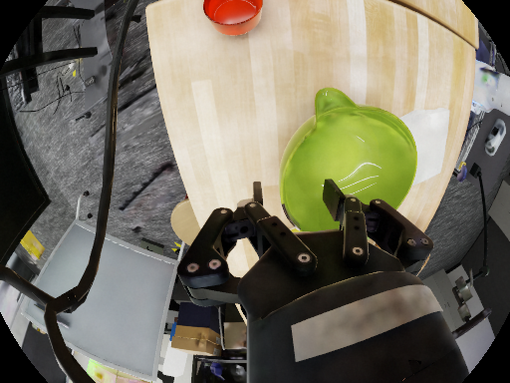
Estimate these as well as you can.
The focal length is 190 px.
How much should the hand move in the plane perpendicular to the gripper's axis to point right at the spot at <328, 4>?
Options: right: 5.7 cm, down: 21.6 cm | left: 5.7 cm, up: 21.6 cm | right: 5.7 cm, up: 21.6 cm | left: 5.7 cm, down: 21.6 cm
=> right: 5.7 cm, up: 21.6 cm
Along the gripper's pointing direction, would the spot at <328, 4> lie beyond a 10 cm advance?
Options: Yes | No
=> No
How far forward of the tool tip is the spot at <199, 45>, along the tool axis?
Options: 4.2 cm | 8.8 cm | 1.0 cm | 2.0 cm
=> 8.8 cm
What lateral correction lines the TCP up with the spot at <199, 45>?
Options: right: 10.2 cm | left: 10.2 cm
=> left: 10.2 cm
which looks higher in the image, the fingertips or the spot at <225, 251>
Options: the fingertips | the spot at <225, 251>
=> the fingertips
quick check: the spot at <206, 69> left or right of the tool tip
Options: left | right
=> left
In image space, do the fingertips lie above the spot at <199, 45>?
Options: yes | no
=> no
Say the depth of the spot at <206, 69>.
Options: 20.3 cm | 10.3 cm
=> 20.3 cm
